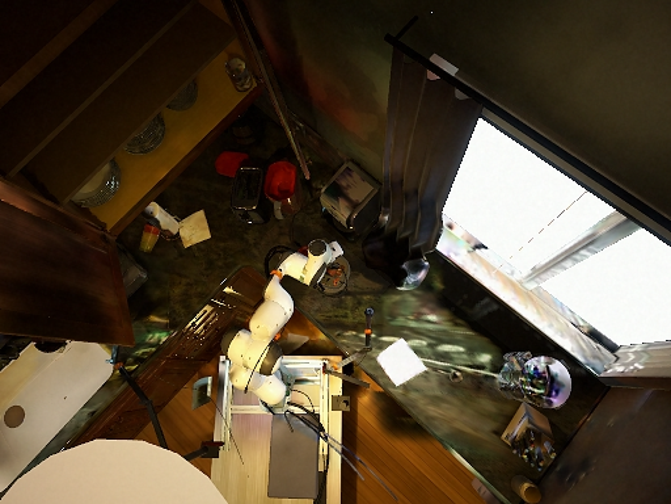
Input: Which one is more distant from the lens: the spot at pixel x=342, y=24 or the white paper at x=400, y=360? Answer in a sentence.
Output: The white paper at x=400, y=360 is further.
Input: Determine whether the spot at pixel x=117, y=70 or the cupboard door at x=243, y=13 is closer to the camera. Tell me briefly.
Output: Closer: the cupboard door at x=243, y=13
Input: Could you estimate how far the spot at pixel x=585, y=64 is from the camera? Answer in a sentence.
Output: I'd say 0.77 metres.
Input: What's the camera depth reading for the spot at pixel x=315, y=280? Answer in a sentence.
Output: The spot at pixel x=315, y=280 sits about 1.76 metres away.
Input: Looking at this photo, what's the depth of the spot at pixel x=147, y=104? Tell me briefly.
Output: 1.60 metres, roughly.
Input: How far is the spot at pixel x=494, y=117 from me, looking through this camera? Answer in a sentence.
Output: The spot at pixel x=494, y=117 sits about 1.02 metres away.
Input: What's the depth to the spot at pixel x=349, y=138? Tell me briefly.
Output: 1.85 metres or so.
